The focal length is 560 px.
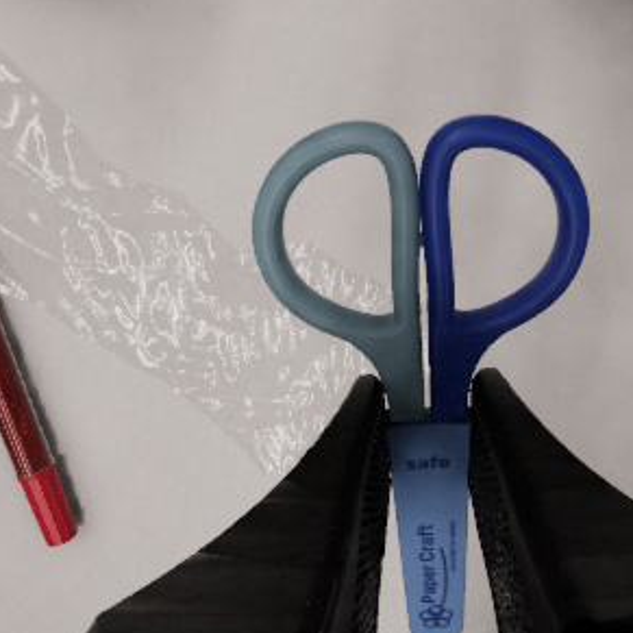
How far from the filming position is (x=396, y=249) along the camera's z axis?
93 mm

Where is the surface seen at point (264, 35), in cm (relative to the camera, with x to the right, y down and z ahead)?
(-1.8, -10.8, 22.0)

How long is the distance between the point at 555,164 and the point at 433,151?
0.019 metres

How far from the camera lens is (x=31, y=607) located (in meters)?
0.311

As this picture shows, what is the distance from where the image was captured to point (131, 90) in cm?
23.4

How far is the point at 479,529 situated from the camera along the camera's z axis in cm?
10.2

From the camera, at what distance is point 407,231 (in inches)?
3.60

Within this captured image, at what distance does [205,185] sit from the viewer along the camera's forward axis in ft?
0.786

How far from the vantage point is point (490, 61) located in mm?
208

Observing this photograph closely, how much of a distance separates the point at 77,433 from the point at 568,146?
0.250m

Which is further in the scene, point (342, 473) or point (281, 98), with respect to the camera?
point (281, 98)

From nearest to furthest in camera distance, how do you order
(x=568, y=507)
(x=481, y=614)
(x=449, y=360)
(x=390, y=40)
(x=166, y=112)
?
(x=568, y=507) → (x=449, y=360) → (x=390, y=40) → (x=166, y=112) → (x=481, y=614)

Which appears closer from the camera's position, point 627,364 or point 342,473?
point 342,473

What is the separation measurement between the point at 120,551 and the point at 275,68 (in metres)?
0.235

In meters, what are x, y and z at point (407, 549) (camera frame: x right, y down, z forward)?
(0.021, 0.052, 0.125)

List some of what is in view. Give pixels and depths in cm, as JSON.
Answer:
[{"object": "blue scissors", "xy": [386, 353], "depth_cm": 10.3}]

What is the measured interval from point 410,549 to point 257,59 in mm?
186

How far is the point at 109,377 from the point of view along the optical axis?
270 mm
